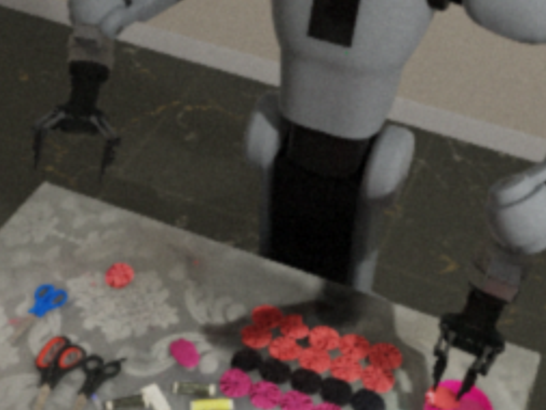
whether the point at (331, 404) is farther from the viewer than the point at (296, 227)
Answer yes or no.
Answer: no
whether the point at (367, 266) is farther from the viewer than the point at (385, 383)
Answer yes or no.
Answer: yes
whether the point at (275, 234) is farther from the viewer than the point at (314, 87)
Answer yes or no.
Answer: yes
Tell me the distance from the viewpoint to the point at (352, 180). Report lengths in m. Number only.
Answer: 1.79
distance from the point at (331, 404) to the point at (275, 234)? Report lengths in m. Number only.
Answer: 0.45
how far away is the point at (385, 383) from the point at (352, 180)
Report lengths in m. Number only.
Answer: 0.35
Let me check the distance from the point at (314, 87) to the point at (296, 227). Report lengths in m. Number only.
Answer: 0.34
